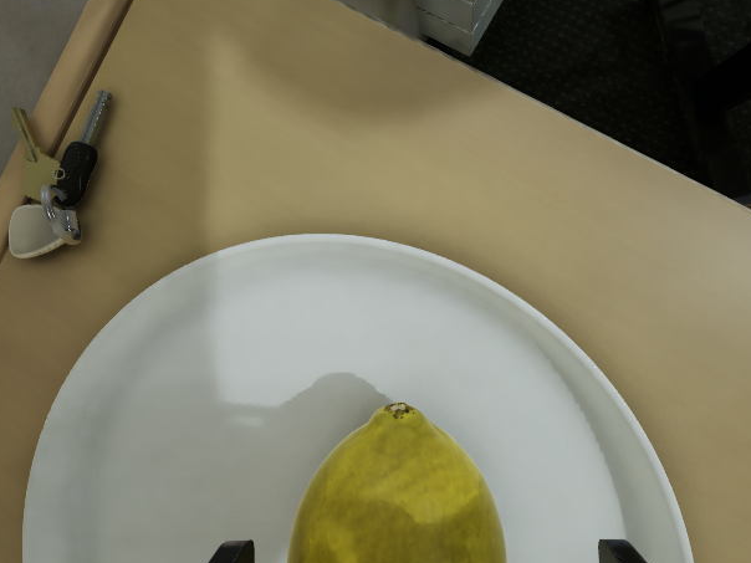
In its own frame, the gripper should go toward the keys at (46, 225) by 177 millimetres to the left and 100 millimetres up.
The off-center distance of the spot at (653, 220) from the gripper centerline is 91 millimetres to the right.
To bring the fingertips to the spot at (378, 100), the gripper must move 18 millimetres to the left, 152 millimetres up and 39 millimetres forward.
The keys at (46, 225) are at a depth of 157 millimetres.
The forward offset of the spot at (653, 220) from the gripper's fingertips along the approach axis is 28 millimetres.
